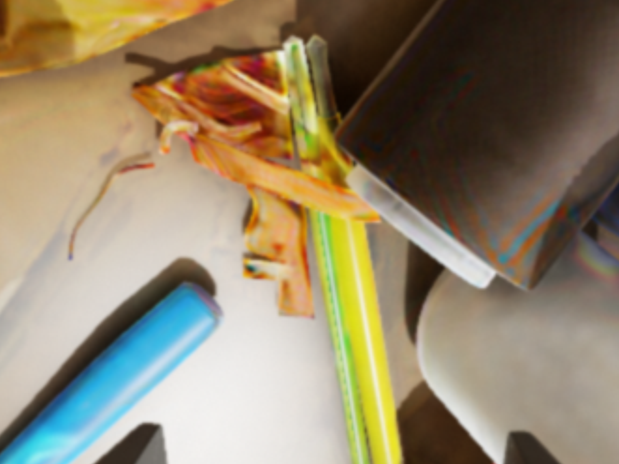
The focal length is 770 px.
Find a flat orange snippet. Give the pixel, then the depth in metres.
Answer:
[273,219], 0.179 metres

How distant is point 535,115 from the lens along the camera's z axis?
13.2cm

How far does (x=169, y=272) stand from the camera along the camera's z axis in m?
0.180

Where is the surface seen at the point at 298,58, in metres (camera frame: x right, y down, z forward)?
(-0.002, -0.037, 0.163)

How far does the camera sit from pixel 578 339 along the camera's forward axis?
154 mm

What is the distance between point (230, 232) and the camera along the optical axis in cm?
18.1

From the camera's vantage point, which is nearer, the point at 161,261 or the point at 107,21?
the point at 107,21

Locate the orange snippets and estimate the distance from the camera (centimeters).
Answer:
[223,120], 16.7 centimeters

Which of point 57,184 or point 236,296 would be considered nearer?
point 57,184

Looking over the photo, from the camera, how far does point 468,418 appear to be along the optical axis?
17.8 centimetres

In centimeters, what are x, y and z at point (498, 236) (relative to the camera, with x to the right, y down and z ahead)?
(3.4, 0.1, 13.7)

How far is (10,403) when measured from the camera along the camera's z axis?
0.598ft

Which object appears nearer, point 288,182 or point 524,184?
point 524,184

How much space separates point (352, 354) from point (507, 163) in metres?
0.082

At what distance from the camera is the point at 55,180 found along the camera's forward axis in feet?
0.540

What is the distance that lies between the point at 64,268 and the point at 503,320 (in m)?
0.098

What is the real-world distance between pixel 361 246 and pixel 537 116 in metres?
0.062

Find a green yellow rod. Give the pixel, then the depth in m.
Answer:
(337, 319), 0.192 m

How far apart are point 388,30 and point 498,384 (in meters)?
0.082

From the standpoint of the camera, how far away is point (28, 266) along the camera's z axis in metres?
0.170
